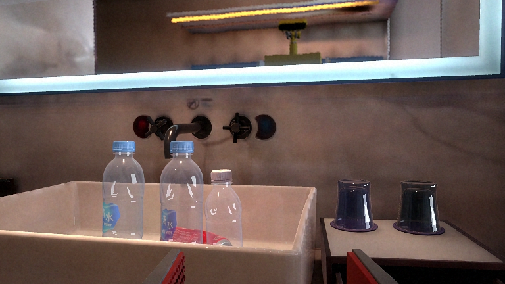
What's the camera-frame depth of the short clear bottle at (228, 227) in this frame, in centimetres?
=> I'd estimate 49.8 cm.
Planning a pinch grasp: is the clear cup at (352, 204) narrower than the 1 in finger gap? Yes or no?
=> no
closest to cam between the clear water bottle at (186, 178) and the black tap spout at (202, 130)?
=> The clear water bottle sits closer.
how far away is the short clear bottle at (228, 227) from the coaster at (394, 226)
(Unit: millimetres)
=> They're about 344 mm apart.
